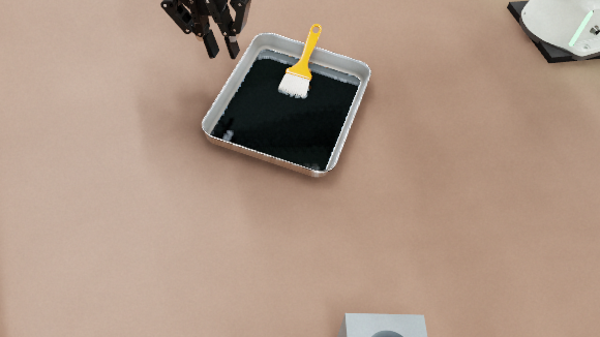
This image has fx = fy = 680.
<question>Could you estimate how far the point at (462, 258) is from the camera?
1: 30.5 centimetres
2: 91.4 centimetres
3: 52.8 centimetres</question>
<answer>2</answer>
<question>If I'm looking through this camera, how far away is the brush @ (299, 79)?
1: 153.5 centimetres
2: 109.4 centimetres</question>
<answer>2</answer>
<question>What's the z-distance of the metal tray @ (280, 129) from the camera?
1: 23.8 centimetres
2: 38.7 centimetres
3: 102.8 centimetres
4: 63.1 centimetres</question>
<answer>3</answer>
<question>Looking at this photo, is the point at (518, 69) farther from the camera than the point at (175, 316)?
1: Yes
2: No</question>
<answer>1</answer>
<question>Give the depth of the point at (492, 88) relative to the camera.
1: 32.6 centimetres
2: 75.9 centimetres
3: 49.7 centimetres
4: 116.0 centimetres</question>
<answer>4</answer>
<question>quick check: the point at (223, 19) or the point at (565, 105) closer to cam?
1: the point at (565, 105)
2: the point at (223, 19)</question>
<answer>2</answer>
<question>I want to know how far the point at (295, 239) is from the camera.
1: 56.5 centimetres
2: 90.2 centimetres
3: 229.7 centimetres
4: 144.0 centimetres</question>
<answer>2</answer>
